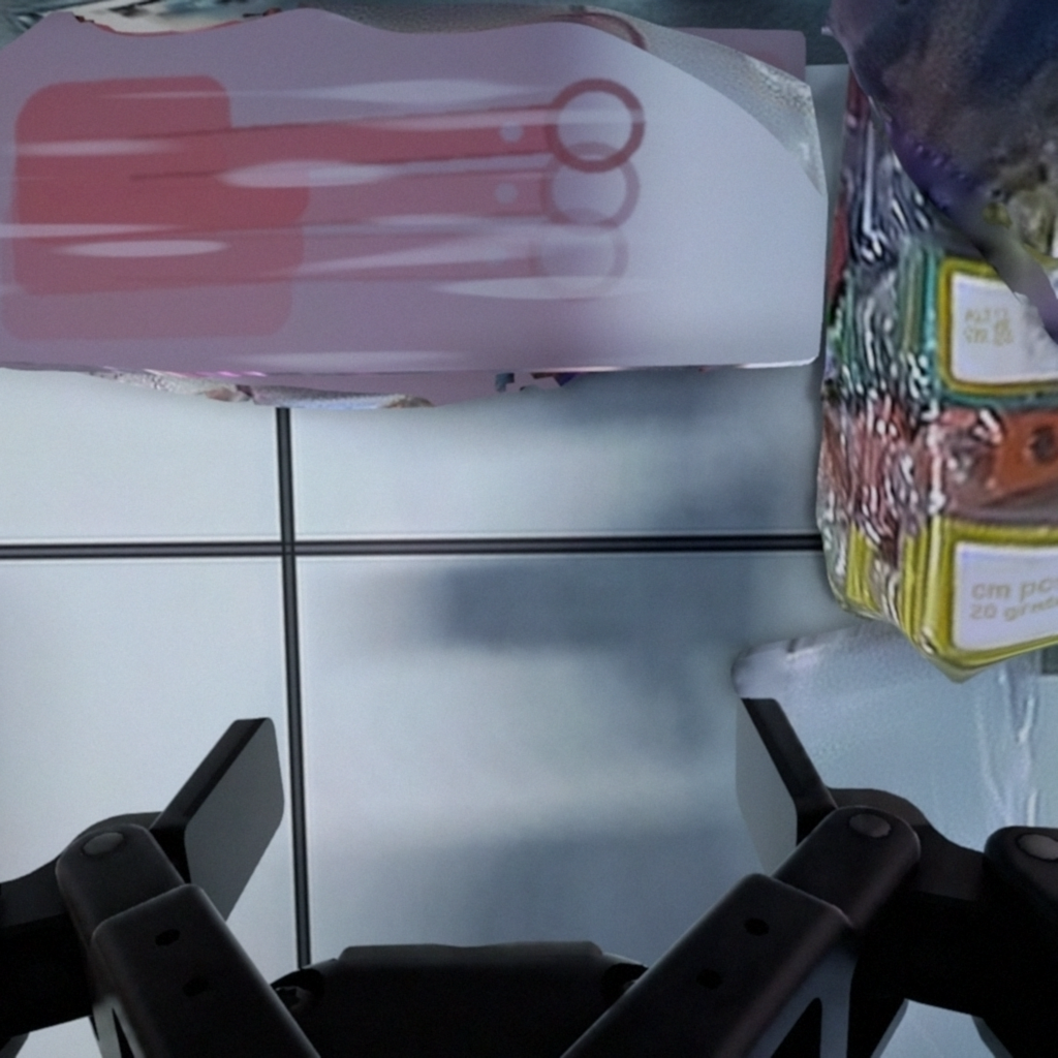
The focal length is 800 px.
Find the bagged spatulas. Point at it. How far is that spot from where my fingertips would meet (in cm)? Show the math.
Where the fingertips would meet: pixel (508, 721), depth ~ 16.6 cm
Bagged spatulas: pixel (353, 205), depth ~ 27.4 cm
Ahead = object depth - fingertip depth = 27.4 - 16.6 = 10.8 cm
Right of the fingertips ~ -5.5 cm
Down from the fingertips ~ -15.0 cm
Total distance = sqrt(ahead**2 + right**2 + down**2) = sqrt(10.8**2 + (-5.5)**2 + (-15.0)**2) = 19.3 cm
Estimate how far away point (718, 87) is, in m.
0.268
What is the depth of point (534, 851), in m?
0.316
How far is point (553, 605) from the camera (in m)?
0.310
